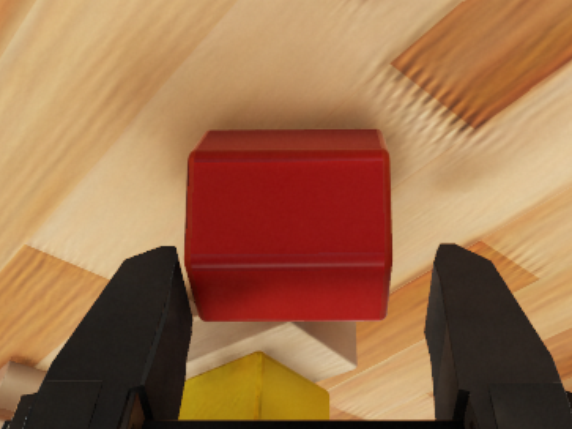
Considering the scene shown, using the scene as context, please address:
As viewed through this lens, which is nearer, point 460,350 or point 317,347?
point 460,350

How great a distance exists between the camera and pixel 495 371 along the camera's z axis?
0.363 ft

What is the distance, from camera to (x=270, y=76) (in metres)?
0.145

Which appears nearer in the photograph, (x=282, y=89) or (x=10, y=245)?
(x=282, y=89)

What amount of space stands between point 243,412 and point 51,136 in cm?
7.9

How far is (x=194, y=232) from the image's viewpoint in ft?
0.437

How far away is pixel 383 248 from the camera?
0.130m

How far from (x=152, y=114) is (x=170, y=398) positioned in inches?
2.49

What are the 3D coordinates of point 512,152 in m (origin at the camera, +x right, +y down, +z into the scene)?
(0.054, -0.015, 0.159)

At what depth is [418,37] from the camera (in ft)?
0.446

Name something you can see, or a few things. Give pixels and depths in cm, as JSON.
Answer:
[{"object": "red hexagonal prism", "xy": [295, 262], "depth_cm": 13.1}]

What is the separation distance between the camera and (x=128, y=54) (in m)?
0.142

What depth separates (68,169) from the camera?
169mm

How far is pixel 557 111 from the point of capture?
14.9 centimetres

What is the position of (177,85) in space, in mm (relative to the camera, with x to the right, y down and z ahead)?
(-23, -28, 148)

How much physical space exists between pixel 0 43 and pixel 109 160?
1.42 inches

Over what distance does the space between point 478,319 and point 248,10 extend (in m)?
0.073
